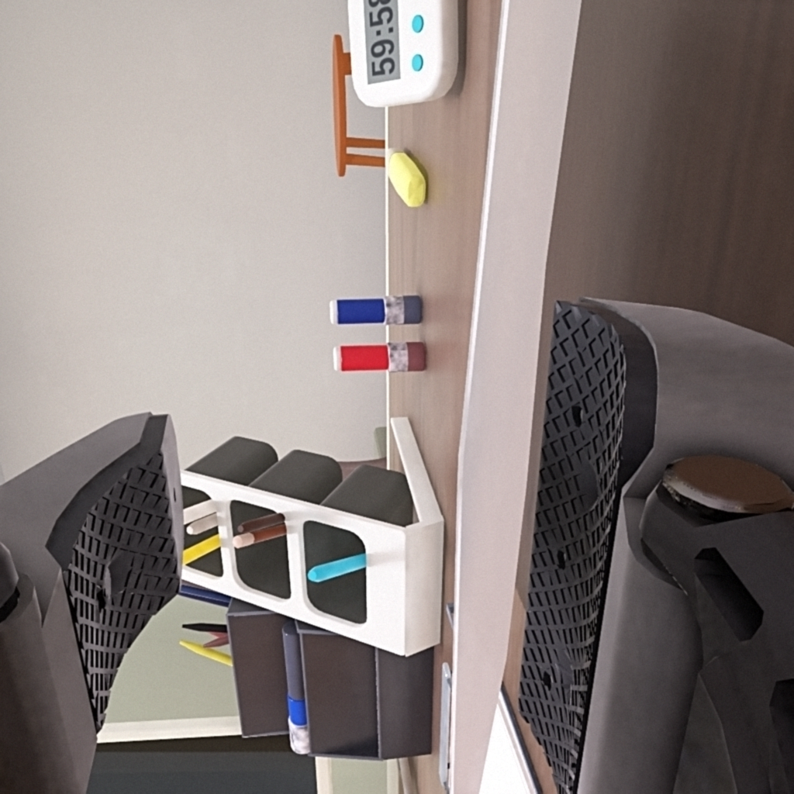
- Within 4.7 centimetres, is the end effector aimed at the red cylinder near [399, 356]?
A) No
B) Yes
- A
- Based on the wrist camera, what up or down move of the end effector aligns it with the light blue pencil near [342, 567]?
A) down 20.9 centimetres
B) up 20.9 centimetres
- A
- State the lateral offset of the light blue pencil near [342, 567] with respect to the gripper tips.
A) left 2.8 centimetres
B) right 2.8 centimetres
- A
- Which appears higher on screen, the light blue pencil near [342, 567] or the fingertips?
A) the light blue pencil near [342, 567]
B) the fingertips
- B
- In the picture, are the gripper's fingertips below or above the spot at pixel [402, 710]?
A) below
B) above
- B
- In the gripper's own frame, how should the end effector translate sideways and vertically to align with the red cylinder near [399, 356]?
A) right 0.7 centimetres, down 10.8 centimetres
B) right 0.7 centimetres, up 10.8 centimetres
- A
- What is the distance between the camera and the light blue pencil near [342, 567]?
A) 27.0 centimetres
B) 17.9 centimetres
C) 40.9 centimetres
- C
